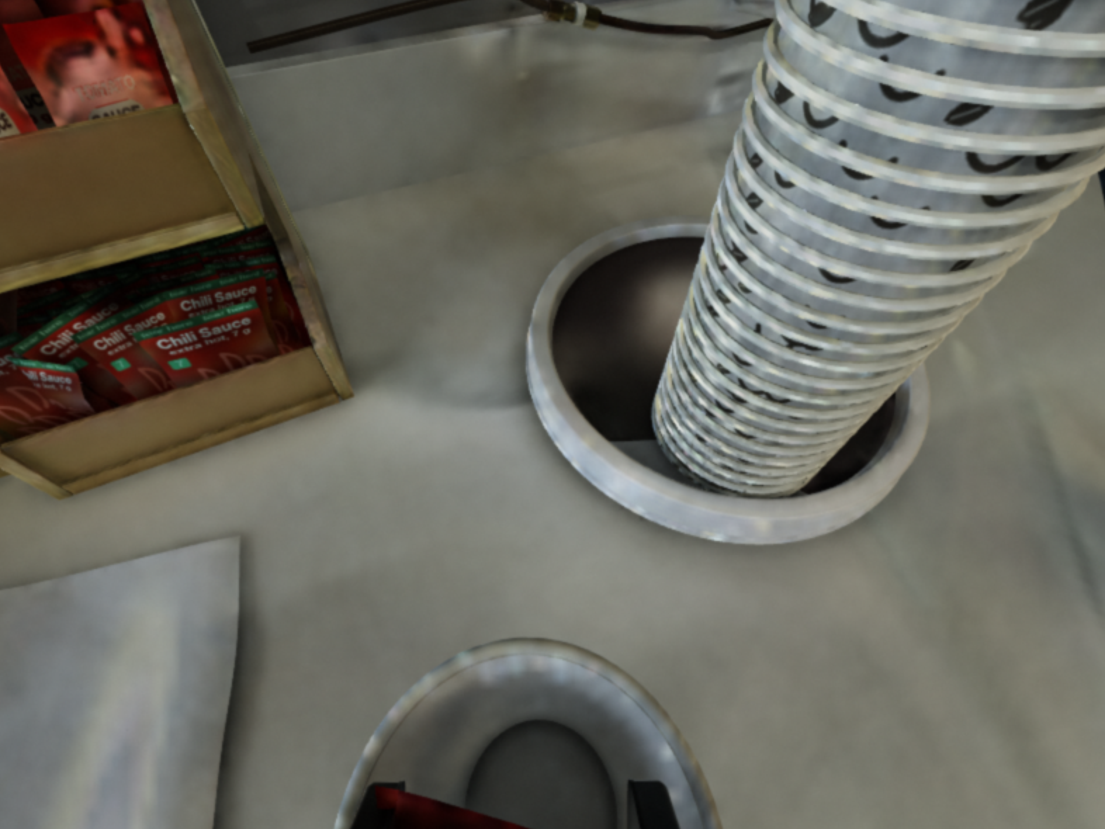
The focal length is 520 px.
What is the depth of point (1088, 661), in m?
0.238
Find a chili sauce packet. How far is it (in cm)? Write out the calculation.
Location: (222, 342)
Edges: (197, 316), (216, 376)
Span in the image = sqrt((216 - 197)**2 + (376 - 316)**2) = 63 px
True span ~ 3.3 cm
Depth = focal length * true span / span in the image = 520 * 3.3 / 63 = 27.2 cm
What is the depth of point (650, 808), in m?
0.093
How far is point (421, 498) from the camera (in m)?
0.288
